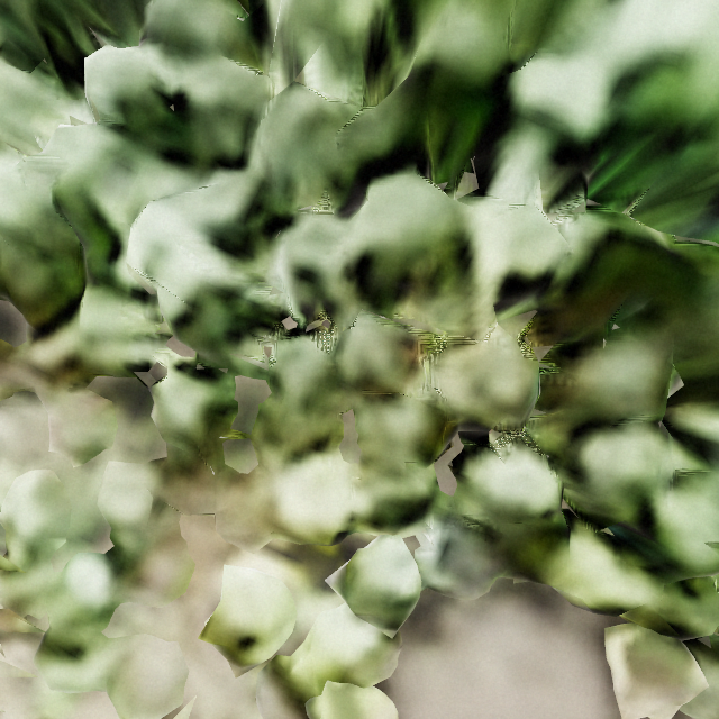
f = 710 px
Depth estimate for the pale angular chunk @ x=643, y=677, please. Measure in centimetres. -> Around 9.5cm.
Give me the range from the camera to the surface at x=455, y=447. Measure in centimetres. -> About 10.6cm from the camera.
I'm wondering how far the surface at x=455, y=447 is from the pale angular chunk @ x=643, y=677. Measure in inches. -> Roughly 1.6in in a straight line.
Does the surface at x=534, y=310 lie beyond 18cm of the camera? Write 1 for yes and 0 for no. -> 0
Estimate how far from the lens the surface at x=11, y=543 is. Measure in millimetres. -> Looks like 106mm.
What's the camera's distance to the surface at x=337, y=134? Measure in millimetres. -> The camera is 85mm from the surface at x=337, y=134.
